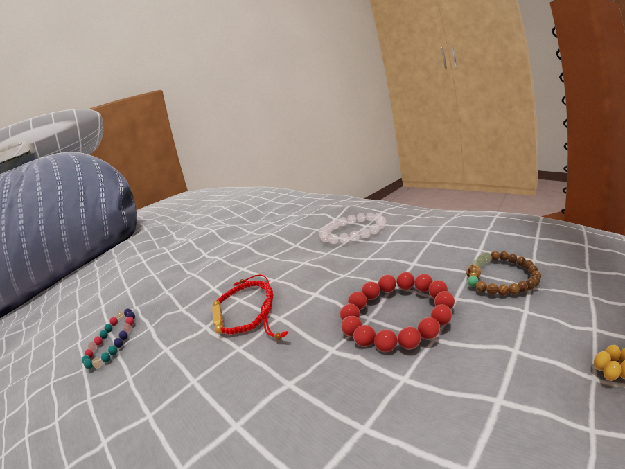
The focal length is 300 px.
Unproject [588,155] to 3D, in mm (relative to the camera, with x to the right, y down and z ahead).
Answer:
(610, -183, 441)

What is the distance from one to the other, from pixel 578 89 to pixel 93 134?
3.498ft

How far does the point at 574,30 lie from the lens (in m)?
0.346

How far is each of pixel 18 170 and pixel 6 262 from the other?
171 mm

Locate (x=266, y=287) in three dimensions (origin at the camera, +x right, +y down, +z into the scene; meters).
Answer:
(-0.038, 0.043, 0.238)

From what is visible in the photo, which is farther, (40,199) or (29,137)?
(29,137)

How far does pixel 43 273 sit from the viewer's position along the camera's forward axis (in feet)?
1.165

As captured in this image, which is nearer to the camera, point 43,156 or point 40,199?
point 40,199

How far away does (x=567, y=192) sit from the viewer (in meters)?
0.542

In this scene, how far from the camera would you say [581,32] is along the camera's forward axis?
333 mm

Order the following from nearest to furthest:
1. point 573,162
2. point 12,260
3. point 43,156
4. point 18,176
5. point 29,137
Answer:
point 12,260
point 18,176
point 29,137
point 43,156
point 573,162

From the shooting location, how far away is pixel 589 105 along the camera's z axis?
0.395 m

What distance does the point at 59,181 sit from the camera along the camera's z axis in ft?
1.207

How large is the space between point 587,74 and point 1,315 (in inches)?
48.72

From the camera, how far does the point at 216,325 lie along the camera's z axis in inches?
7.83

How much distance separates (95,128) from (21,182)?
216mm

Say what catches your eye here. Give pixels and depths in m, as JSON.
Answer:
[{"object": "red bead bracelet", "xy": [404, 279], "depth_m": 0.203}, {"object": "red cord bracelet", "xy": [267, 305], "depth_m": 0.213}, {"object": "brown bead bracelet", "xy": [474, 271], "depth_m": 0.192}, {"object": "pale pink bead bracelet", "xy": [326, 237], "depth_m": 0.328}, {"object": "multicoloured bead bracelet", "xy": [130, 322], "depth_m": 0.228}]

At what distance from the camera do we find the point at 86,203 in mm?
394
